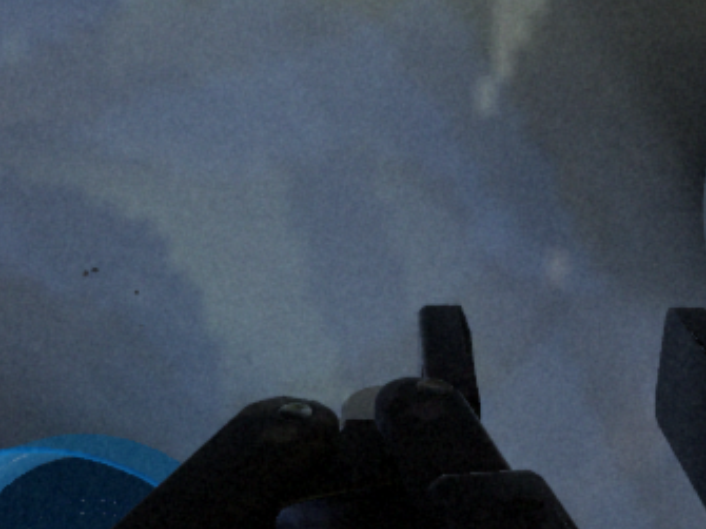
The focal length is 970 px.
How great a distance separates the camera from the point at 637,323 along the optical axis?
29.6 centimetres

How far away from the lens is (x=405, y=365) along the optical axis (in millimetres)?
295

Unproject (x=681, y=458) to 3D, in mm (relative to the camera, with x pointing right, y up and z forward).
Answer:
(53, -31, 156)

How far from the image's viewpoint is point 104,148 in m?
0.288

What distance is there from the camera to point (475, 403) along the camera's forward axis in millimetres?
132

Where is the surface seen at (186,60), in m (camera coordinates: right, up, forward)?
(-0.049, 0.060, 0.286)

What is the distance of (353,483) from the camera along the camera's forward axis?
4.61 inches

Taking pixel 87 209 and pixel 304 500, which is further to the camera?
pixel 87 209

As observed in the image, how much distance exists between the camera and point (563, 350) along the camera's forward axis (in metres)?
0.296

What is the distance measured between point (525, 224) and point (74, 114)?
0.138 m

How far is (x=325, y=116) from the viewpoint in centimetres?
28.7

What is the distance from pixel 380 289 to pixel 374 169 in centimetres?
3.6

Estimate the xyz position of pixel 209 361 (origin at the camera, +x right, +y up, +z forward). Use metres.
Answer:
(-0.043, -0.029, 0.295)

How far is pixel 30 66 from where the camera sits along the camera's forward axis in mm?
286

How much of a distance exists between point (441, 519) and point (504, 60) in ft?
0.687

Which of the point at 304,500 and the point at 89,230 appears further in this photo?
the point at 89,230

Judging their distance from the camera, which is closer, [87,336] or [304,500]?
[304,500]

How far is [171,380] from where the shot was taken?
29.6cm

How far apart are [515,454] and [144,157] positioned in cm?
14.4

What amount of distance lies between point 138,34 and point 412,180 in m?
0.091

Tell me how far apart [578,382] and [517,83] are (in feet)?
0.305
